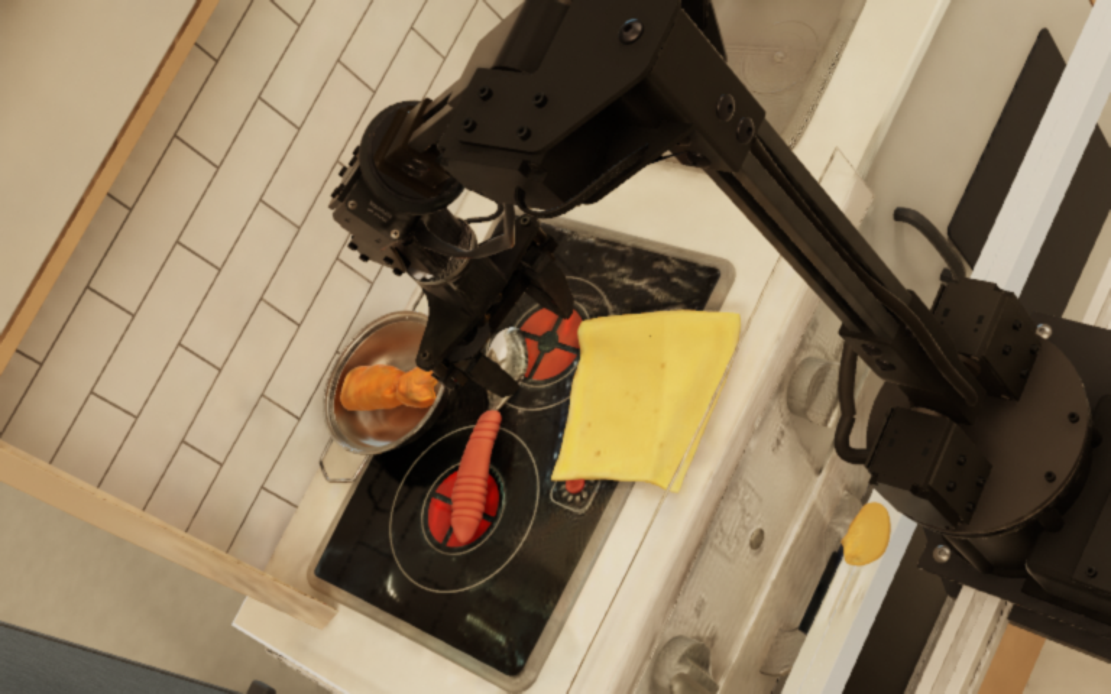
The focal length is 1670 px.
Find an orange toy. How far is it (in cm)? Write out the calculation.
Pixel: (382, 382)
Edges: (388, 366), (388, 409)
Size in the image = 409 - 366 = 43 px
True size ≈ 2.7 cm
Depth = focal length × true size / size in the image = 1670 × 2.7 / 43 = 104.9 cm
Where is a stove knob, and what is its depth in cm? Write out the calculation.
Pixel: (820, 385)
Edges: (812, 422), (814, 357)
Size in the image = √((814 - 812)² + (422 - 357)²) = 65 px
True size ≈ 3.8 cm
Depth = focal length × true size / size in the image = 1670 × 3.8 / 65 = 97.6 cm
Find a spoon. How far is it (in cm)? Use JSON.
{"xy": [473, 479], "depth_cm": 99.0}
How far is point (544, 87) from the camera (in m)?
0.52
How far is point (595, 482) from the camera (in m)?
0.96
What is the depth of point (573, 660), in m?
0.92
